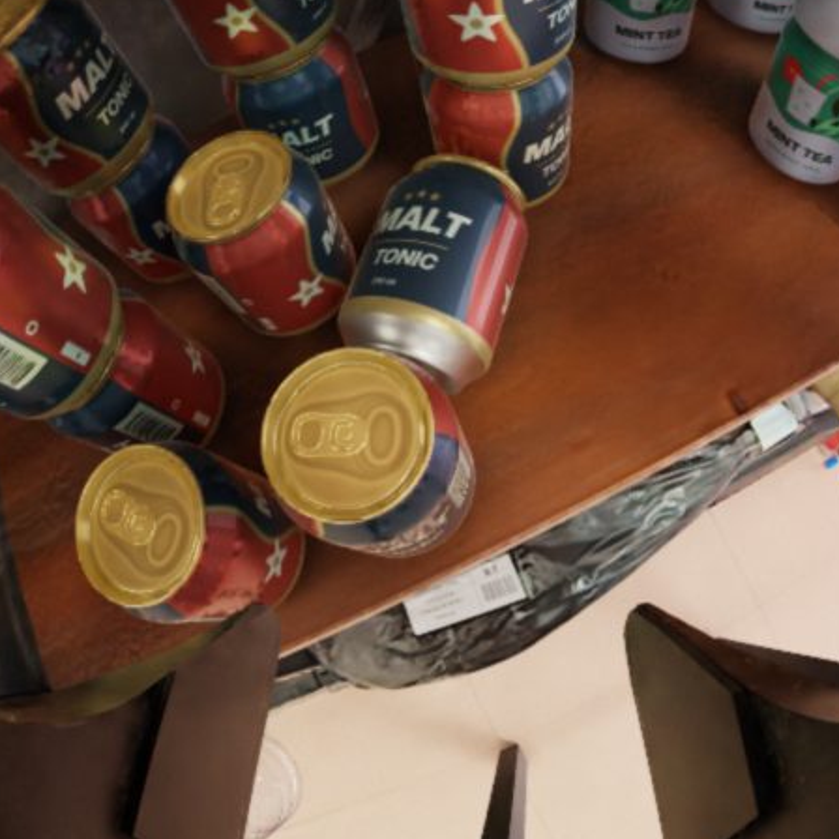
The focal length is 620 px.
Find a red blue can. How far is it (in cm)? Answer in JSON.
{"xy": [452, 300], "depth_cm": 22.1}
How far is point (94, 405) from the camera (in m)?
0.202
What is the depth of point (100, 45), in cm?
17.1
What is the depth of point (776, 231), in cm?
27.8
